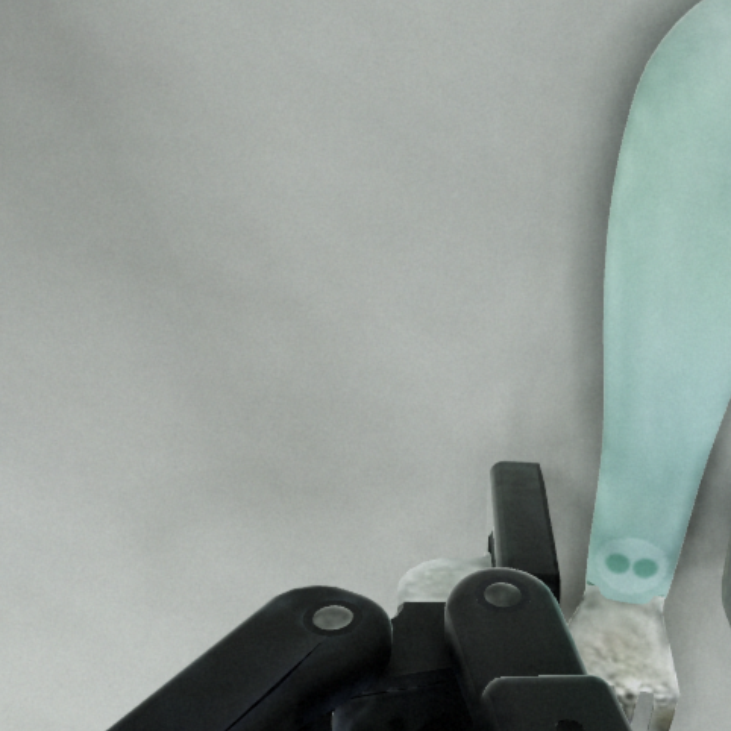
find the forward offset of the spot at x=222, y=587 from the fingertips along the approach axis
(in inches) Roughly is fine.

About 1 in.

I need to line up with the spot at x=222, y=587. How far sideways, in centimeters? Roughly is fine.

Just about 7 cm left.

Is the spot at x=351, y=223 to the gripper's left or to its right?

Left for the spot at x=351, y=223.

